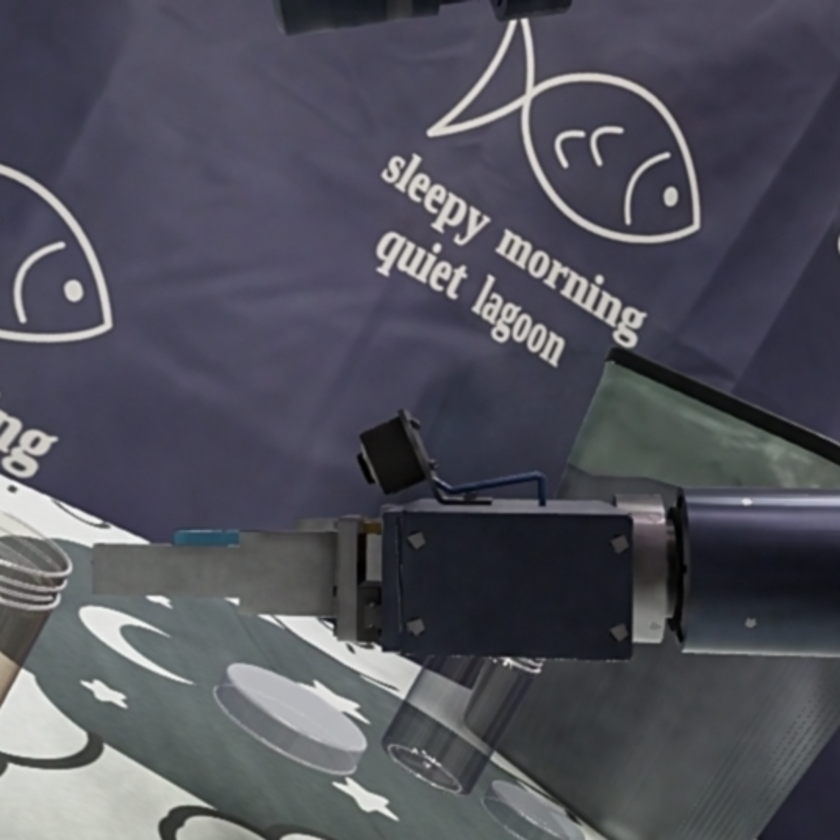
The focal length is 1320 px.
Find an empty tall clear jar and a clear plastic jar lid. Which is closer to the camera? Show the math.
Empty tall clear jar: at (430, 740), depth ≈ 73.3 cm
Clear plastic jar lid: at (296, 726), depth ≈ 65.3 cm
Comparison: 65.3 < 73.3
Closer: clear plastic jar lid
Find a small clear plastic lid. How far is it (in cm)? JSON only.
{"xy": [524, 817], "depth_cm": 72.9}
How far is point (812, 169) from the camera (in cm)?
104.2
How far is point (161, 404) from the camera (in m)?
0.947
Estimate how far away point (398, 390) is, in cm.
100.8
